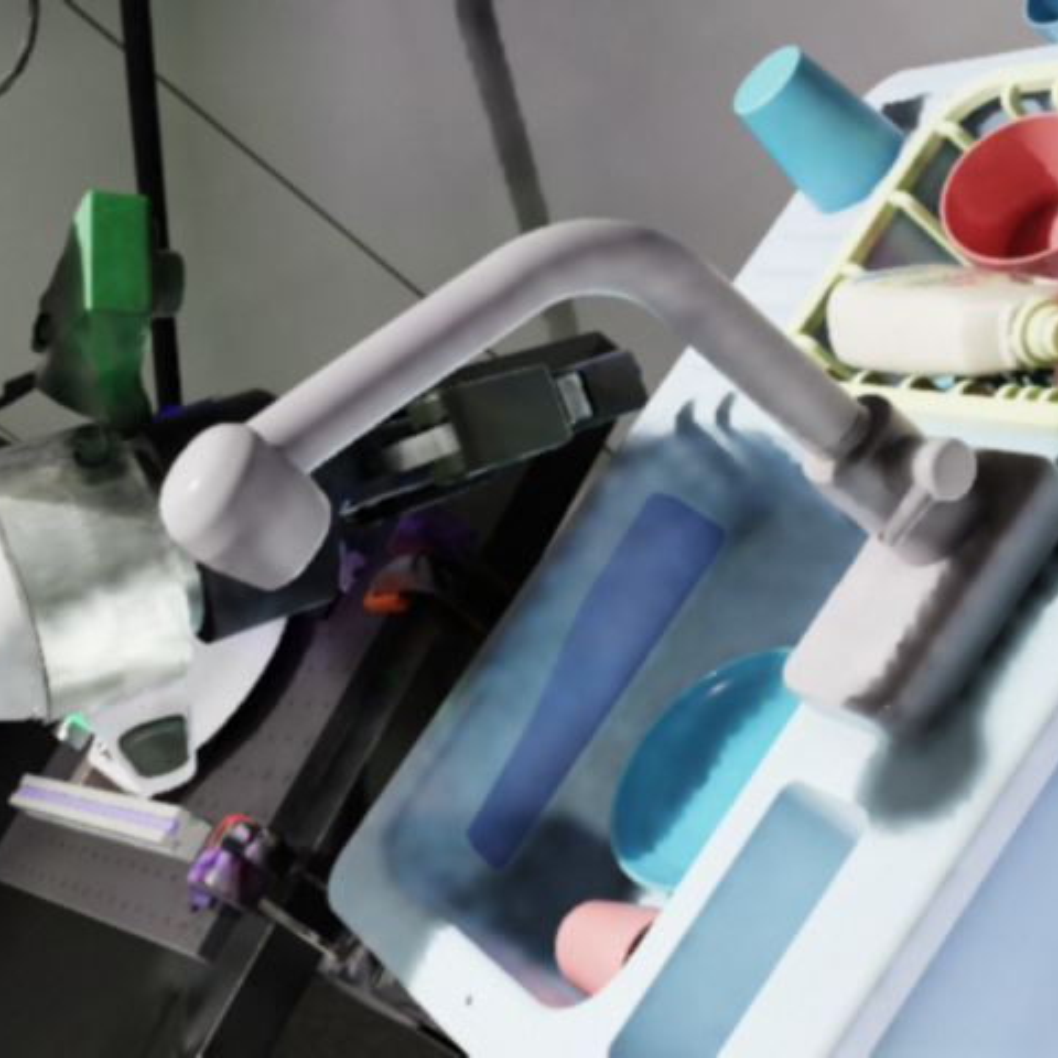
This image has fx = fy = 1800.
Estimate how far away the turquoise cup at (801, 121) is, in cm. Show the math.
True size ≈ 6.2 cm
Edges: (747, 77), (877, 185)
Apparent size = √((877 - 747)² + (185 - 77)²) = 169 px
Depth = focal length · true size / apparent size = 1800 · 6.2 / 169 = 66.0 cm
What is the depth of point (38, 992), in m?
1.213
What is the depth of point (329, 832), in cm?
101.5
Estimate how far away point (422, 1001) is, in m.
0.582
